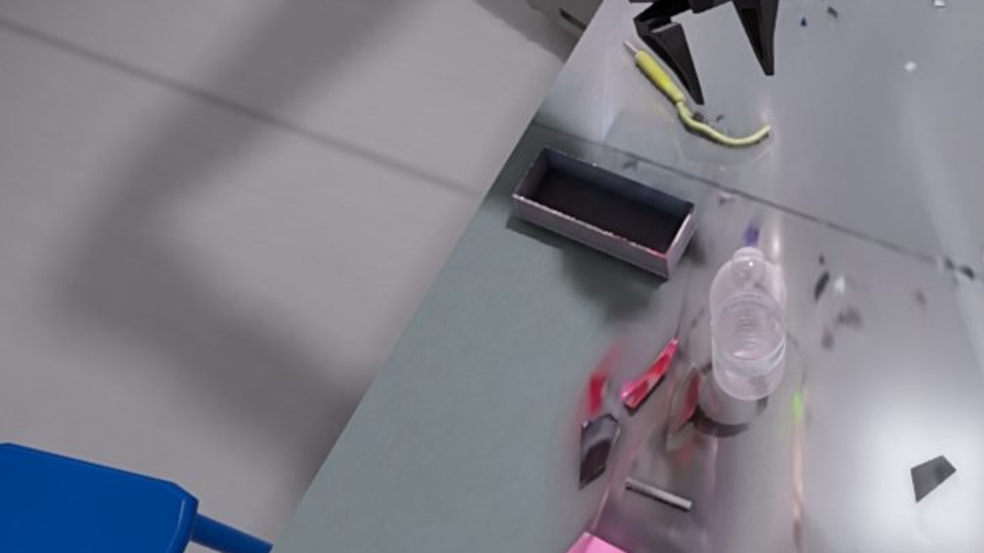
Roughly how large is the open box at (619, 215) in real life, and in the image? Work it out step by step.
Actual size ~ 17.7 cm
Endpoints: (523, 177), (687, 243)
Apparent size = sqrt((687 - 523)**2 + (243 - 177)**2) = 177 px
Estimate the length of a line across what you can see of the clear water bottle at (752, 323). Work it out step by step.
Actual size ~ 6.1 cm
Endpoints: (711, 323), (785, 323)
Apparent size = 785 - 711 = 74 px
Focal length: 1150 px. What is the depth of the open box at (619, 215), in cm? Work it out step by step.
Depth = focal length * actual size / apparent size = 1150 * 17.7 / 177 = 115.0 cm
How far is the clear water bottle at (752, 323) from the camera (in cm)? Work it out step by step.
Depth = focal length * actual size / apparent size = 1150 * 6.1 / 74 = 94.8 cm
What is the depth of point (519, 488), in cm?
100.4
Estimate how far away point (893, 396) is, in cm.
103.5
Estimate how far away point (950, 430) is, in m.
1.014
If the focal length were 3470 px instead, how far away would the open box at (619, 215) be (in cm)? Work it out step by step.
Depth = focal length * actual size / apparent size = 3470 * 17.7 / 177 = 347.0 cm
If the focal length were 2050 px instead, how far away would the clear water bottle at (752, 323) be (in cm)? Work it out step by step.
Depth = focal length * actual size / apparent size = 2050 * 6.1 / 74 = 169.0 cm
